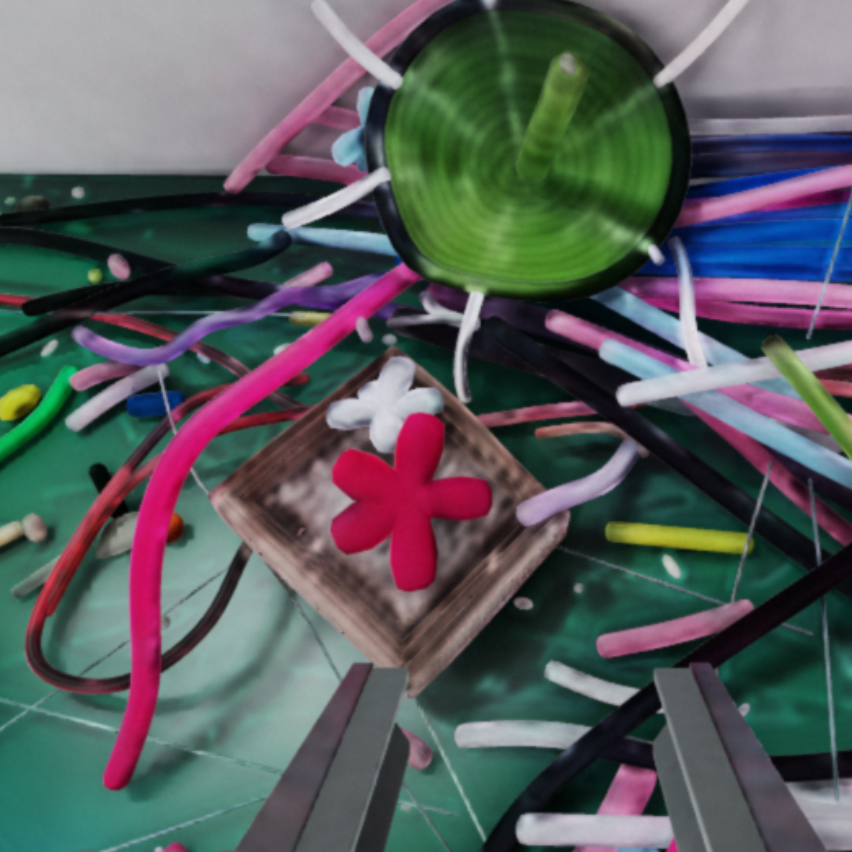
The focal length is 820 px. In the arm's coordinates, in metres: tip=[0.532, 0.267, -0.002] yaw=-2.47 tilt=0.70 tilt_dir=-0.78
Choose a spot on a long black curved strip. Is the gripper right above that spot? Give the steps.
Long black curved strip: pixel (505, 830)
Going straight down, the gripper lands at: (560, 761)
Offset right in the image ≈ -0.014 m
Offset up in the image ≈ -0.019 m
Image right, in the arm's axes = (cos(yaw), sin(yaw)) = (cos(-2.47), sin(-2.47)) = (-0.783, -0.622)
Image up, in the arm's axes = (-sin(yaw), cos(yaw)) = (0.622, -0.783)
Move = offset right × image right + offset up × image up = -0.014 × (-0.783, -0.622) + (-0.019) × (0.622, -0.783) = (-0.001, 0.024) m
Goal = tip + move = (0.532, 0.267) + (-0.001, 0.024) = (0.531, 0.291) m
Distance to move = √((-0.001)² + 0.024²) = 0.024 m
Lined up (within 0.02 m)? 0.024 ≥ 0.02, so no
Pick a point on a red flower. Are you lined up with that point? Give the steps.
Red flower: pixel (360, 527)
Going straight down, the gripper lands at: (560, 761)
Offset right in the image ≈ -0.054 m
Offset up in the image ≈ 0.057 m
Image right, in the arm's axes = (cos(yaw), sin(yaw)) = (cos(-2.47), sin(-2.47)) = (-0.783, -0.622)
Image up, in the arm's axes = (-sin(yaw), cos(yaw)) = (0.622, -0.783)
Move = offset right × image right + offset up × image up = -0.054 × (-0.783, -0.622) + 0.057 × (0.622, -0.783) = (0.078, -0.011) m
Goal = tip + move = (0.532, 0.267) + (0.078, -0.011) = (0.610, 0.256) m
Distance to move = √(0.078² + (-0.011)²) = 0.079 m
Lined up (within 0.02 m)? 0.079 ≥ 0.02, so no
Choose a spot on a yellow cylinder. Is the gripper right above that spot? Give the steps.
Yellow cylinder: pixel (688, 538)
Going straight down, the gripper lands at: (560, 761)
Offset right in the image ≈ 0.045 m
Offset up in the image ≈ 0.066 m
Image right, in the arm's axes = (cos(yaw), sin(yaw)) = (cos(-2.47), sin(-2.47)) = (-0.783, -0.622)
Image up, in the arm's axes = (-sin(yaw), cos(yaw)) = (0.622, -0.783)
Move = offset right × image right + offset up × image up = 0.045 × (-0.783, -0.622) + 0.066 × (0.622, -0.783) = (0.006, -0.080) m
Goal = tip + move = (0.532, 0.267) + (0.006, -0.080) = (0.538, 0.187) m
Distance to move = √(0.006² + (-0.080)²) = 0.080 m
Lined up (within 0.02 m)? 0.080 ≥ 0.02, so no
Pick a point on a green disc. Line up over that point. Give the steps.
Green disc: pixel (536, 181)
Going straight down, the gripper lands at: (560, 761)
Offset right in the image ≈ -0.002 m
Offset up in the image ≈ 0.198 m
Image right, in the arm's axes = (cos(yaw), sin(yaw)) = (cos(-2.47), sin(-2.47)) = (-0.783, -0.622)
Image up, in the arm's axes = (-sin(yaw), cos(yaw)) = (0.622, -0.783)
Move = offset right × image right + offset up × image up = -0.002 × (-0.783, -0.622) + 0.198 × (0.622, -0.783) = (0.125, -0.154) m
Goal = tip + move = (0.532, 0.267) + (0.125, -0.154) = (0.657, 0.113) m
Distance to move = √(0.125² + (-0.154)²) = 0.198 m
Lined up before moving (within 0.02 m)? 0.198 ≥ 0.02, so no
